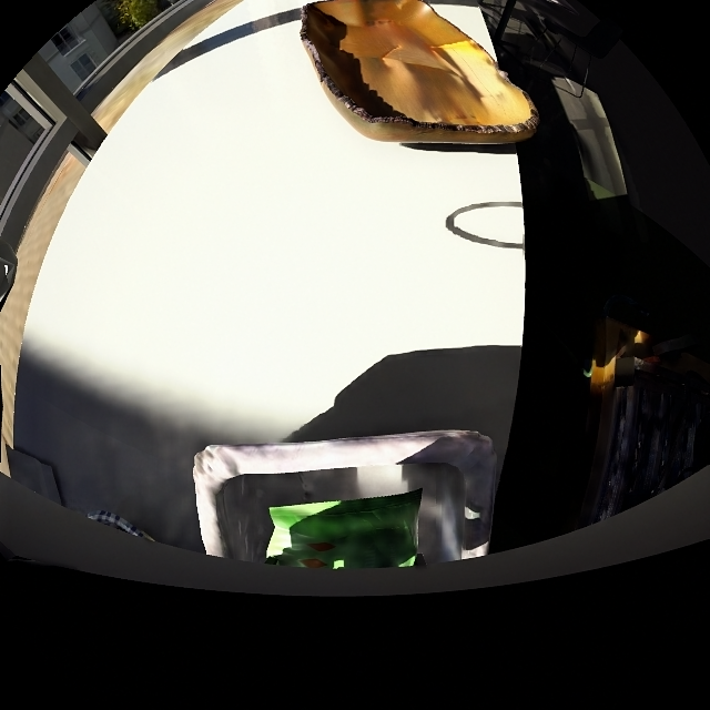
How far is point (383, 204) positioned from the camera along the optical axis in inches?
10.70

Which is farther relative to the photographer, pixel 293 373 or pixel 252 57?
pixel 252 57

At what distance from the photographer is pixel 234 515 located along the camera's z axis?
0.608ft

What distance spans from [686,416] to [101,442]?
2.252 ft

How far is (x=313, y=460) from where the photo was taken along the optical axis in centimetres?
15.7

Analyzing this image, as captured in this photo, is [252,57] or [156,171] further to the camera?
[252,57]

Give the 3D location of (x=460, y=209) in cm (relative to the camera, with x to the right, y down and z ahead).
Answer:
(10.8, -14.9, 27.2)

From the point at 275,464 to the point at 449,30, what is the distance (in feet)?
2.115

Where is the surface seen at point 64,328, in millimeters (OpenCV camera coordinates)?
(-366, -33, 256)

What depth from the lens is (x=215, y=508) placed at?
0.510 feet

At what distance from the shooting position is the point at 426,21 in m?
0.291

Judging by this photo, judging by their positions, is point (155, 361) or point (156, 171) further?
point (156, 171)

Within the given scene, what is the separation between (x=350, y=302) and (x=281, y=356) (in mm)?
75

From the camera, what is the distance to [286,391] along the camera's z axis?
0.250 metres

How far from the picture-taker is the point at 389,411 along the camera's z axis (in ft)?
0.815

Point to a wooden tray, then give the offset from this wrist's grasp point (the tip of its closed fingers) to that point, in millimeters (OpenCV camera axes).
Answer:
(396,85), offset (59, -477, 115)

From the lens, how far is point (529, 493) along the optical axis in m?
0.510

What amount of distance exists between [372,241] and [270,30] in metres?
0.567
